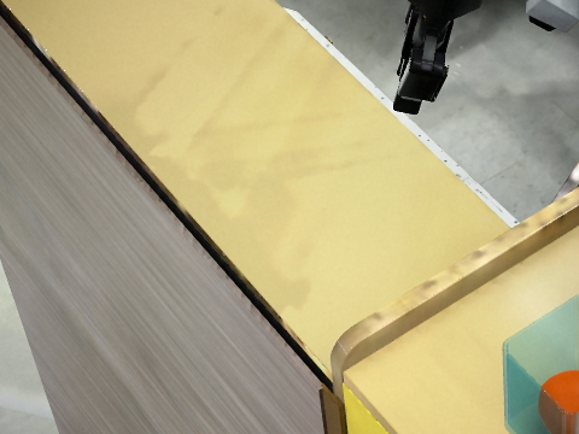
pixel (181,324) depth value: 4 ft.
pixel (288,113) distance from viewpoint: 4 ft.
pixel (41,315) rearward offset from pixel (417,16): 1 ft.
